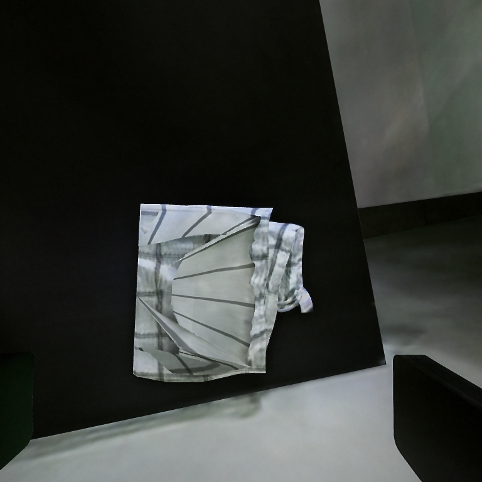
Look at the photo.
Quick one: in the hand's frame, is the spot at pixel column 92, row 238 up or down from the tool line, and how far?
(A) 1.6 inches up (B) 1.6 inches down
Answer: A
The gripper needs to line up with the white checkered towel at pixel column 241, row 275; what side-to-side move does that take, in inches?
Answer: 0.3 inches right.
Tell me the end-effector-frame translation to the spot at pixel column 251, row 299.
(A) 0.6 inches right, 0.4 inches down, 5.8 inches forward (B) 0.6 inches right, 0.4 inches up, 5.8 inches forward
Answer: A
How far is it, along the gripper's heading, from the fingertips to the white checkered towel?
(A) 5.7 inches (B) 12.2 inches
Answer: A
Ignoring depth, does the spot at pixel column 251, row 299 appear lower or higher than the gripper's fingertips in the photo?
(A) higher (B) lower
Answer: A
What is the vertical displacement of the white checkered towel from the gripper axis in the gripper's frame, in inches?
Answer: 0.4 inches up.
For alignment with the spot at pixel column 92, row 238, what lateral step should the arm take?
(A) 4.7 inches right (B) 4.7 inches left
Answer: B
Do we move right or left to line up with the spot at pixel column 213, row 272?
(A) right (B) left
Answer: B
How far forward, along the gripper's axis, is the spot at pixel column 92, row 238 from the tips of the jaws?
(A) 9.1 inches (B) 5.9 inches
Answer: B
